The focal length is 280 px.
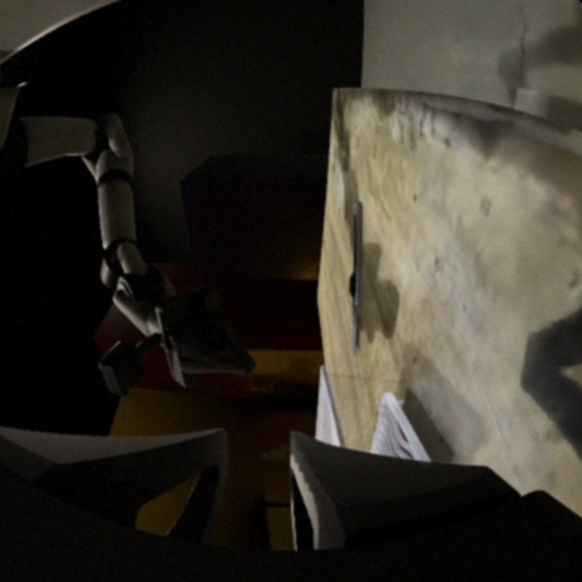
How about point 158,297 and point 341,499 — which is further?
point 158,297

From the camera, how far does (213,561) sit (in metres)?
0.013

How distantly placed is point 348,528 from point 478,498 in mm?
12

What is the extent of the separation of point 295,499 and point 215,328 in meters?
0.241

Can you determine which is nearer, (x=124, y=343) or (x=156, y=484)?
(x=156, y=484)

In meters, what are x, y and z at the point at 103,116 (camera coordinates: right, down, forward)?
(-0.352, -0.329, 0.376)

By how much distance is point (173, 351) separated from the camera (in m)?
0.281

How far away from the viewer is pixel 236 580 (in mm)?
11

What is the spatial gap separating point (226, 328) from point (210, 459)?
232mm

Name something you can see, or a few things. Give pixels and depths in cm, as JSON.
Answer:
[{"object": "silver box cutter", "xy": [358, 245], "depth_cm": 34.8}, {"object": "translucent plastic lid", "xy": [328, 390], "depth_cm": 17.3}]

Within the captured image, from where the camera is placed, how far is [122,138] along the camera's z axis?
384mm

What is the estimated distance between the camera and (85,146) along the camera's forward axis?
35.4cm

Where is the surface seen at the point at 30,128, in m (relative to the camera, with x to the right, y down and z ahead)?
(-0.364, -0.227, 0.226)

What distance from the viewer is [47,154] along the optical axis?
0.281m

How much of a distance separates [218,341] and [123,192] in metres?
0.294

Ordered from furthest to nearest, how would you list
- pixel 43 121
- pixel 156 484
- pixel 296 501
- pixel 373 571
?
pixel 43 121 > pixel 296 501 > pixel 156 484 > pixel 373 571

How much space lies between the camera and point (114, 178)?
1.230 feet

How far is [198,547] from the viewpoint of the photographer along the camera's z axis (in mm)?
14
